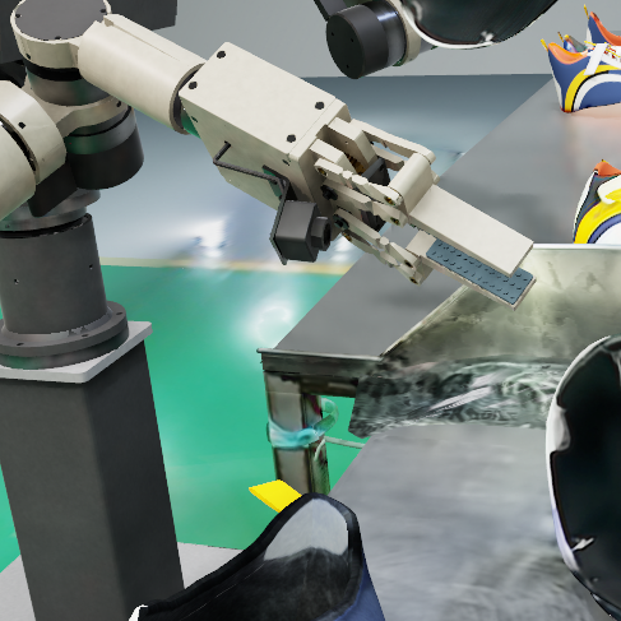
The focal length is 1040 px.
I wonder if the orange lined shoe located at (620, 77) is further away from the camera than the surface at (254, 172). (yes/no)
Yes.
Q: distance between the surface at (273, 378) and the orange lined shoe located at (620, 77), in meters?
1.086
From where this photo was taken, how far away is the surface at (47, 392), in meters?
1.062
